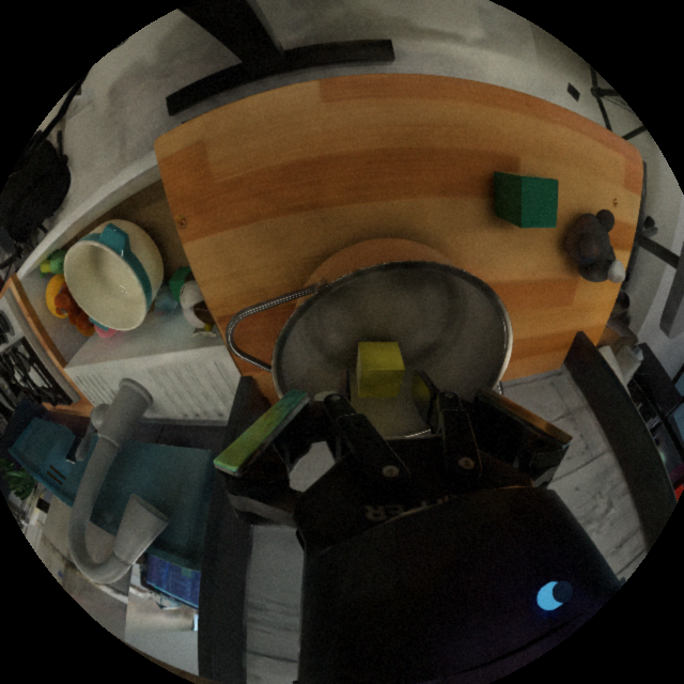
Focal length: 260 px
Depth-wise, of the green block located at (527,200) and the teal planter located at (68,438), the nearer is the green block.
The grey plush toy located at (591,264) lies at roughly 4.5 in from the camera.
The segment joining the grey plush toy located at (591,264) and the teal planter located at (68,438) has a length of 27.3 in.
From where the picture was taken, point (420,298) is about 6.5 in away.
